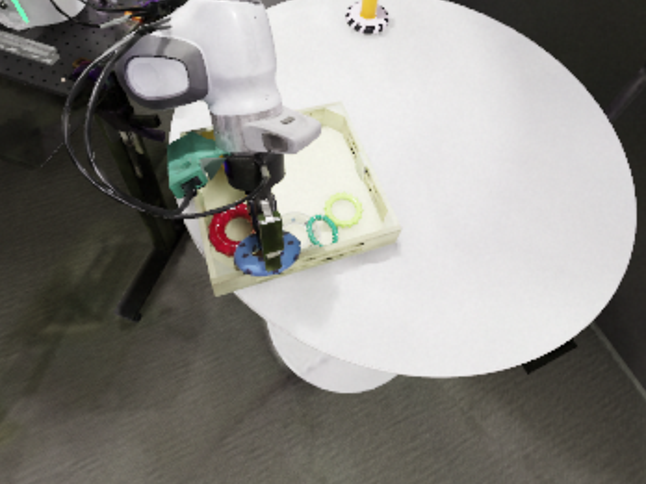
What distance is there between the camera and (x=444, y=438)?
171.1 cm

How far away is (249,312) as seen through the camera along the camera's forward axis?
182.5cm

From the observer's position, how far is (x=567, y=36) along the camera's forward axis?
1444 millimetres

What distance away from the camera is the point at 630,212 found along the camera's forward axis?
2.839 ft

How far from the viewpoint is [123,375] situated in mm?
1710

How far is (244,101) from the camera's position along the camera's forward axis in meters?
0.509

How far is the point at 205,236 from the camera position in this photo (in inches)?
28.35

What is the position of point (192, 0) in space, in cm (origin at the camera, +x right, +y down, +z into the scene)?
(-13.8, -26.2, 46.4)

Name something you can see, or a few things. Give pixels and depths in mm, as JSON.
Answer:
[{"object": "blue ring", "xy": [290, 251], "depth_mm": 685}, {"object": "orange post", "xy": [364, 19], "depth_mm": 996}]

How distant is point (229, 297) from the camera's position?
184.1 centimetres

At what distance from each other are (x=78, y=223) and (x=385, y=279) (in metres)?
1.553

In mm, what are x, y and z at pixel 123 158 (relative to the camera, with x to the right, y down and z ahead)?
(-527, -246, 1260)

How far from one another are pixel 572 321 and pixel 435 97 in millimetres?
489
